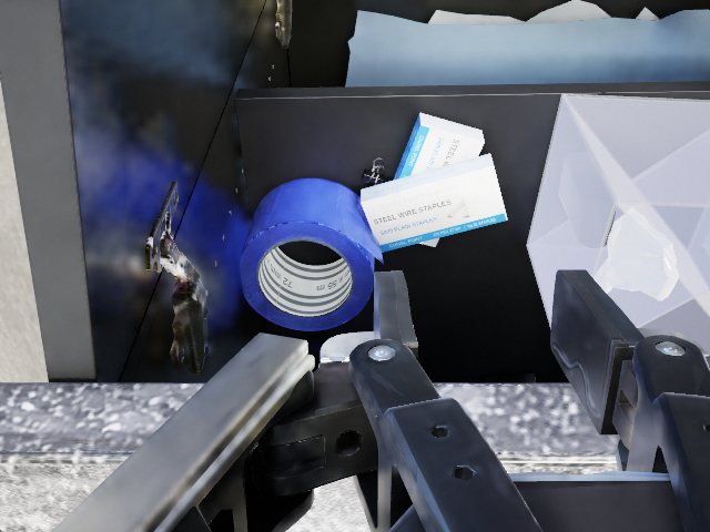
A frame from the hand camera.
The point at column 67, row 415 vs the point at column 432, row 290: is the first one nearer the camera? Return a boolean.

True

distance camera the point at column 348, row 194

60.8 cm

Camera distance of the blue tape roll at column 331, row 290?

63.2 cm

